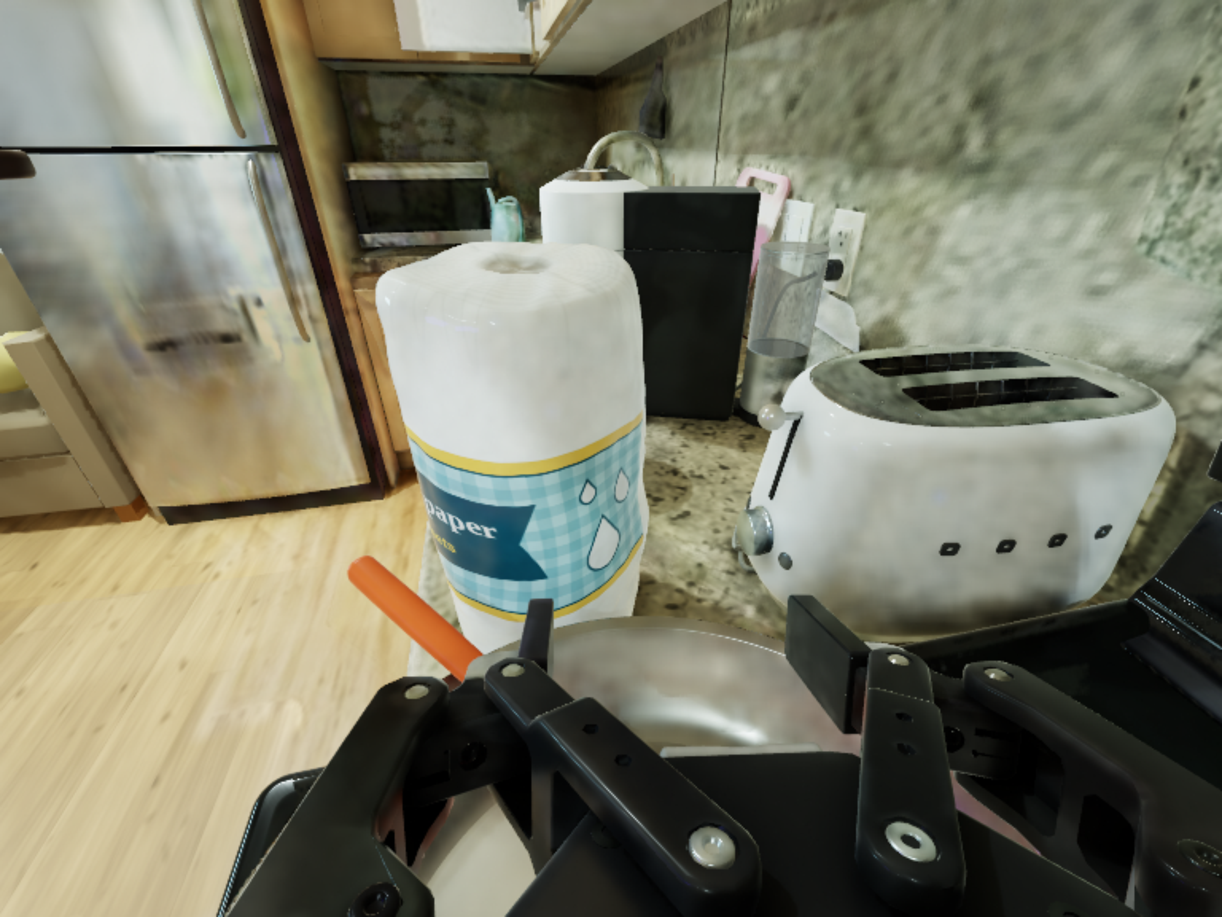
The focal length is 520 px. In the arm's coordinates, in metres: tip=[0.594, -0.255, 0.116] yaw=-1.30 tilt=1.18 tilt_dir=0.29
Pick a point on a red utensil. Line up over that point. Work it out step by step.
Red utensil: at (395, 599)
Where the gripper would land: (650, 830)
Gap right in the image ≈ -0.128 m
Gap up in the image ≈ 0.085 m
Image right, in the arm's axes = (cos(yaw), sin(yaw)) = (cos(-1.30), sin(-1.30)) = (0.267, -0.964)
Image up, in the arm's axes = (-sin(yaw), cos(yaw)) = (0.964, 0.267)
Move = gap right * image right + gap up * image up = -0.128 * (0.267, -0.964) + 0.085 * (0.964, 0.267) = (0.048, 0.146) m
Target = tip + move = (0.594, -0.255) + (0.048, 0.146) = (0.642, -0.109) m
Distance to move = sqrt(0.048^2 + 0.146^2) = 0.154 m
Lined up before moving (within 0.02 m)? 0.154 >= 0.02, so no
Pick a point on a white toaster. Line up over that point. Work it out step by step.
White toaster: at (930, 532)
Where the gripper would land: (650, 830)
Gap right in the image ≈ 0.202 m
Gap up in the image ≈ 0.142 m
Image right, in the arm's axes = (cos(yaw), sin(yaw)) = (cos(-1.30), sin(-1.30)) = (0.267, -0.964)
Image up, in the arm's axes = (-sin(yaw), cos(yaw)) = (0.964, 0.267)
Move = gap right * image right + gap up * image up = 0.202 * (0.267, -0.964) + 0.142 * (0.964, 0.267) = (0.191, -0.157) m
Target = tip + move = (0.594, -0.255) + (0.191, -0.157) = (0.785, -0.412) m
Distance to move = sqrt(0.191^2 + (-0.157)^2) = 0.247 m
Lined up before moving (within 0.02 m)? 0.247 >= 0.02, so no
